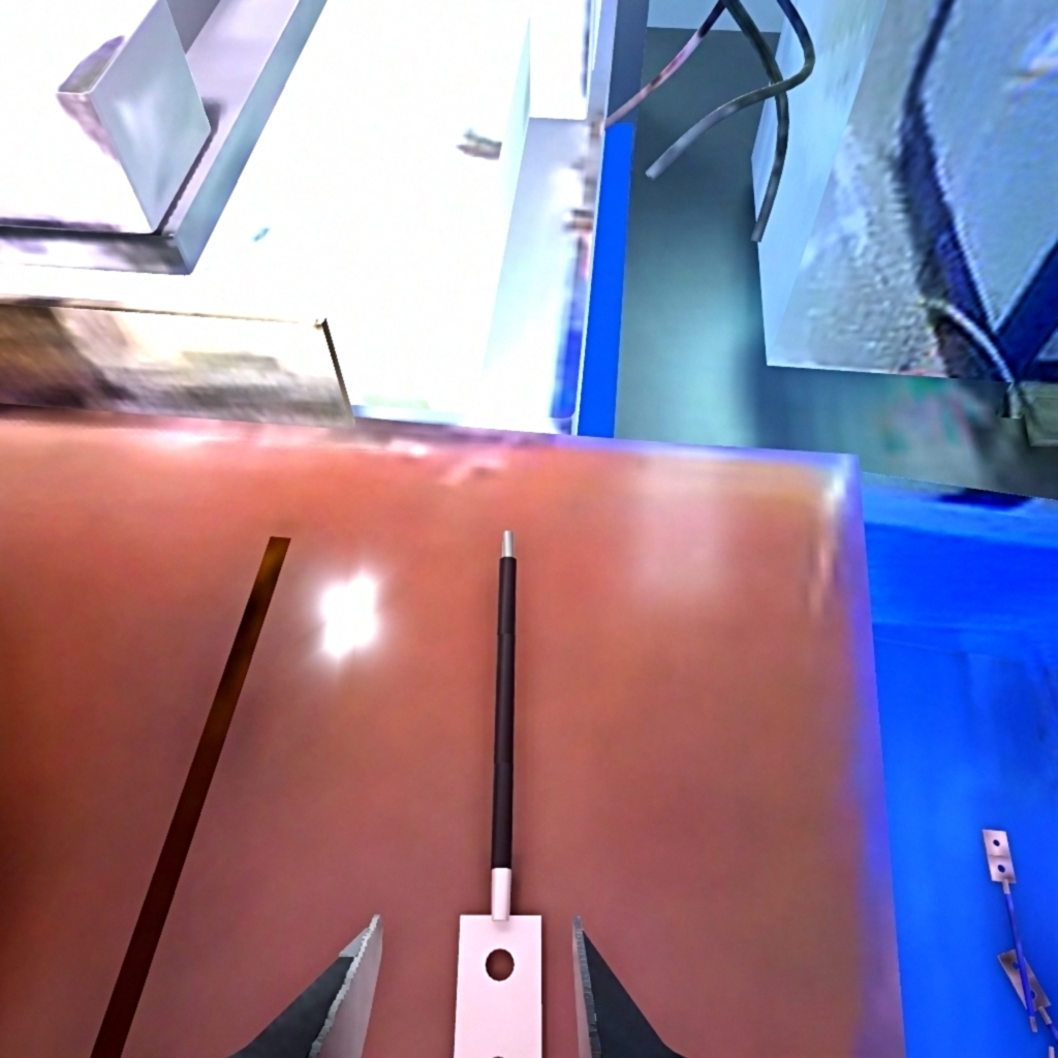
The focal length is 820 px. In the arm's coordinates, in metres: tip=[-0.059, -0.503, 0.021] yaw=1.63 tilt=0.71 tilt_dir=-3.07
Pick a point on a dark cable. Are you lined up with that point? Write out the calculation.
Dark cable: pixel (777, 162)
Where the gripper would land if it went straight down: (493, 967)
Offset right in the image ~ 0.082 m
Offset up in the image ~ 0.219 m
Image right, in the arm's axes = (cos(yaw), sin(yaw)) = (cos(1.63), sin(1.63)) = (-0.059, 0.998)
Image up, in the arm's axes = (-sin(yaw), cos(yaw)) = (-0.998, -0.059)
Move = offset right * image right + offset up * image up = 0.082 * (-0.059, 0.998) + 0.219 * (-0.998, -0.059) = (-0.223, 0.069) m
New position = tip + move = (-0.059, -0.503) + (-0.223, 0.069) = (-0.282, -0.434) m
Distance to move = sqrt((-0.223)**2 + 0.069**2) = 0.233 m
Lined up (within 0.02 m)? 0.233 >= 0.02, so no
